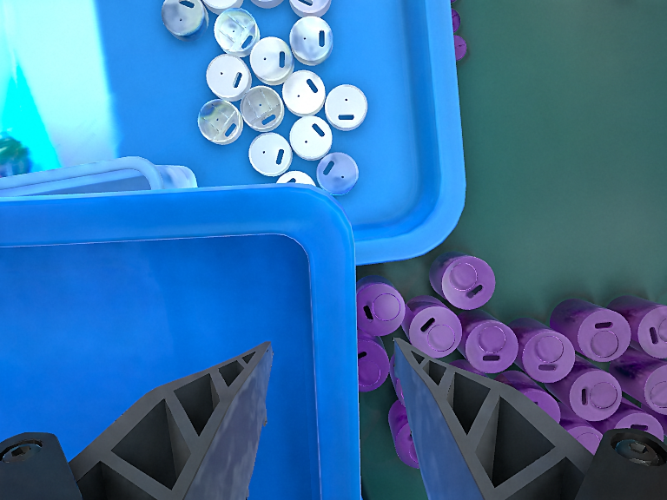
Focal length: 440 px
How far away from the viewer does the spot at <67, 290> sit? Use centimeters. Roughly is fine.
Around 17 cm.
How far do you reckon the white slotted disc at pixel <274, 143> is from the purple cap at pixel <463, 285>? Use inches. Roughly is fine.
approx 5 in
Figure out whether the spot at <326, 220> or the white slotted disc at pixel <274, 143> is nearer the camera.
The spot at <326, 220>, I think.
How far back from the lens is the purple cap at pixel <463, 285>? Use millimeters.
225 mm or so.
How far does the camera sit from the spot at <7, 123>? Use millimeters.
Approximately 245 mm.
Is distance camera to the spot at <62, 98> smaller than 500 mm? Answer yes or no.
yes
